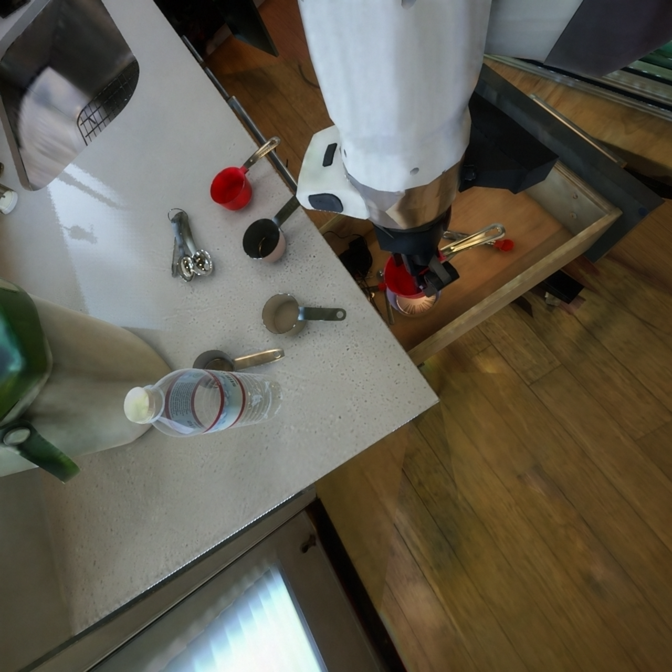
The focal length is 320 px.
What is the depth value of the beige measuring cup at pixel (279, 316) in inches? Round it. -> Roughly 18 inches
What depth would a depth sensor at the camera report for the black wire rack at pixel (117, 106) in inches? Round it. -> Roughly 42 inches
How far would I have to move to get from the beige measuring cup at pixel (279, 316) to the spot at (125, 69) in a straight line in inches? Round it. -> Roughly 50 inches
is the camera less than 49 inches away from the silver measuring spoons at pixel (183, 228) -> Yes
